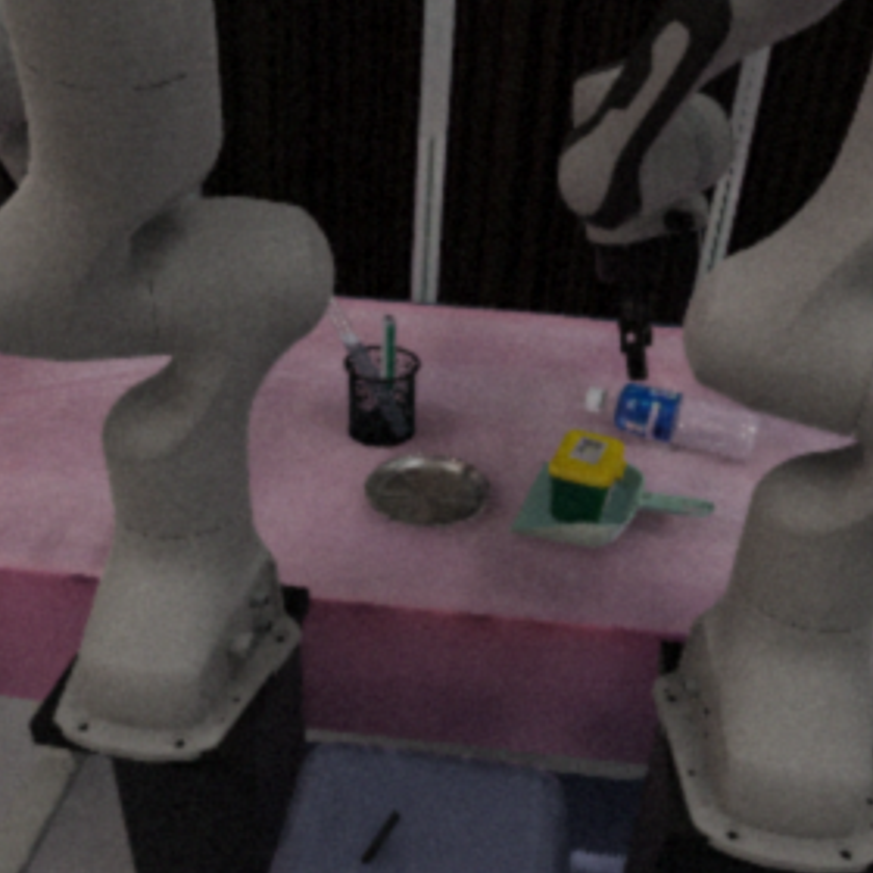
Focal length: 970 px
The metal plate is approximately 14 centimeters in width.
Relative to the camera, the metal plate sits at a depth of 109 centimeters.
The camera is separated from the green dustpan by 110 centimeters.
